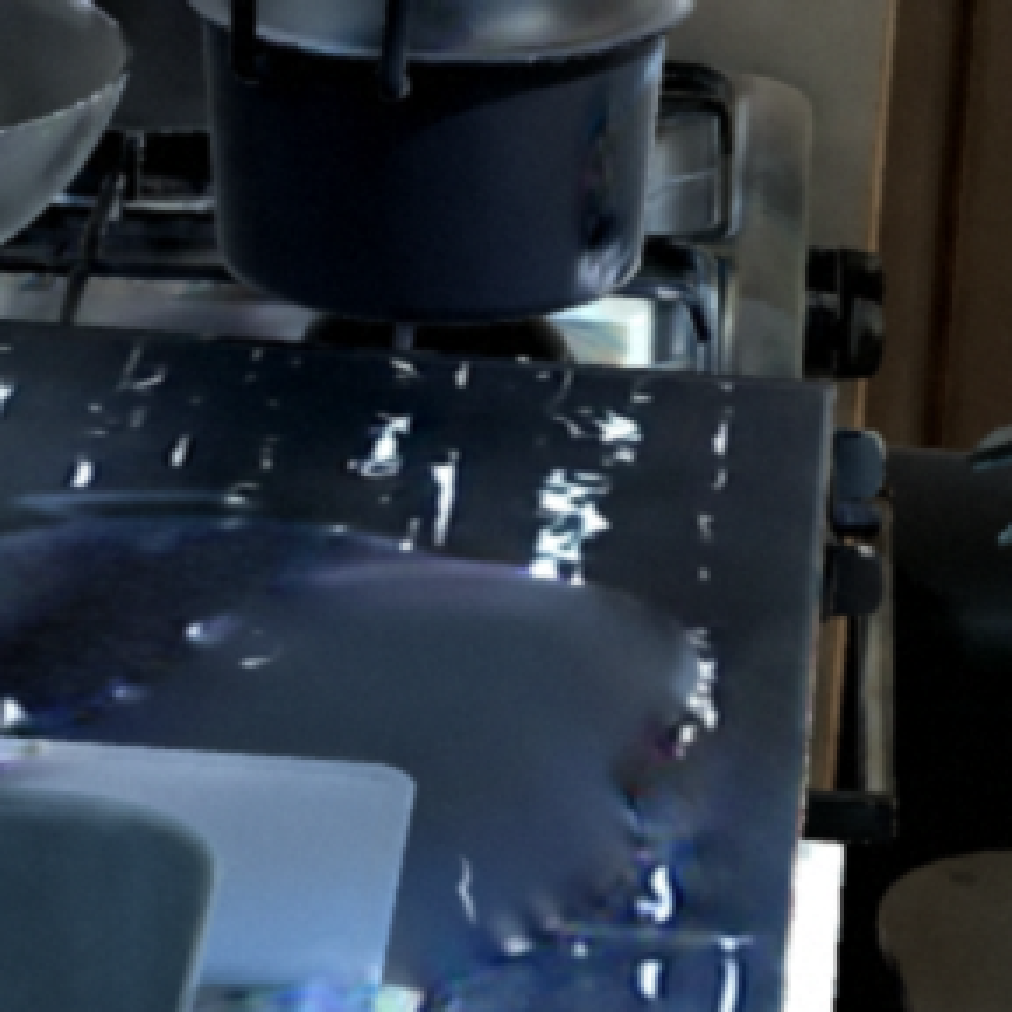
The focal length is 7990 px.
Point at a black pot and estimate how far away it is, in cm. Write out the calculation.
Pixel: (295, 211)
Edge pixels: (210, 144), (647, 185)
Size in the image = √((647 − 210)² + (185 − 144)²) = 439 px
Physical size ≈ 15.8 cm
Distance = focal length × physical size ÷ size in the image = 7990 × 15.8 ÷ 439 = 287.6 cm
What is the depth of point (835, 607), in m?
2.931
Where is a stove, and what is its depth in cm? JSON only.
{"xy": [75, 271], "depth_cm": 291.1}
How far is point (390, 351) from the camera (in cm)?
277.7
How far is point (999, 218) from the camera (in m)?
3.951
